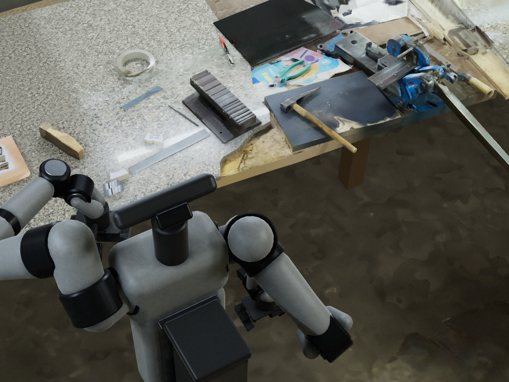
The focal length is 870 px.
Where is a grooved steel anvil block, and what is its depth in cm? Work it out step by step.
Position in the image: (228, 112)
Opposite edges: (189, 80), (244, 133)
Size in pixels = sqrt((244 - 189)^2 + (133 - 80)^2) = 76 px
Physical size ≈ 21.2 cm
Depth = focal length * physical size / size in pixels = 870 * 21.2 / 76 = 242.7 cm
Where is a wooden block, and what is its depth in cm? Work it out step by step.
Position in the image: (52, 135)
Opposite edges: (39, 125), (84, 155)
Size in pixels = sqrt((84 - 39)^2 + (155 - 125)^2) = 54 px
Physical size ≈ 14.2 cm
Depth = focal length * physical size / size in pixels = 870 * 14.2 / 54 = 228.8 cm
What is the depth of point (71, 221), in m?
1.425
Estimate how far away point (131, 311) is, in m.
1.501
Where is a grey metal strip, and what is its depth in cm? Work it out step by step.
Position in the image: (201, 135)
Opposite edges: (129, 171), (207, 132)
Size in pixels = sqrt((207 - 129)^2 + (171 - 132)^2) = 87 px
Physical size ≈ 23.5 cm
Depth = focal length * physical size / size in pixels = 870 * 23.5 / 87 = 235.0 cm
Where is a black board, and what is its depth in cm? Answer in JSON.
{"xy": [282, 27], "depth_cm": 256.5}
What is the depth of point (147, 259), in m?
1.474
